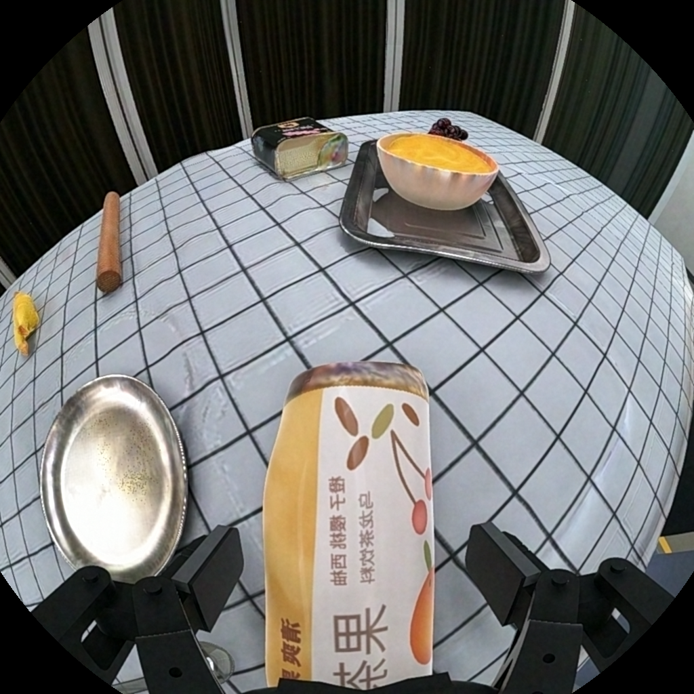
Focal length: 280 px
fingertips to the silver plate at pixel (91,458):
17 centimeters to the left / 0 centimeters up / 3 centimeters forward
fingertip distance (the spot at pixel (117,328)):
23 centimeters
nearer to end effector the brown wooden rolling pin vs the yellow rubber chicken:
the brown wooden rolling pin
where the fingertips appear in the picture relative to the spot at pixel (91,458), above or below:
below
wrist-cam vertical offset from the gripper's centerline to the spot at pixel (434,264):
15 centimeters up
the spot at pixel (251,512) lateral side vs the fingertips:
left
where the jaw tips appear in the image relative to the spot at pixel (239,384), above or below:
below
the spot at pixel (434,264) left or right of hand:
right
